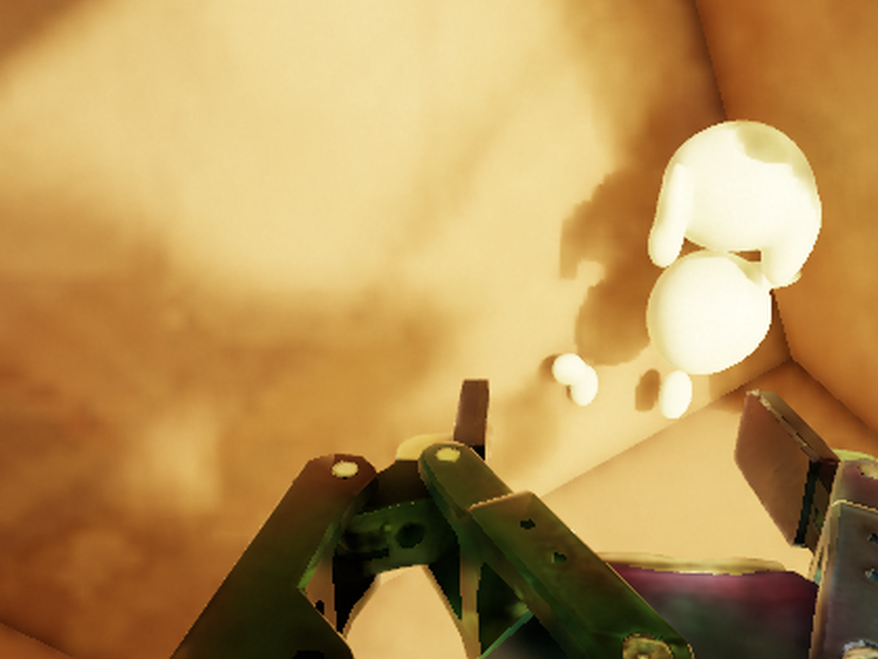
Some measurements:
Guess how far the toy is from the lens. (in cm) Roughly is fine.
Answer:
~18 centimeters
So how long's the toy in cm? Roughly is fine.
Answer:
~8 centimeters
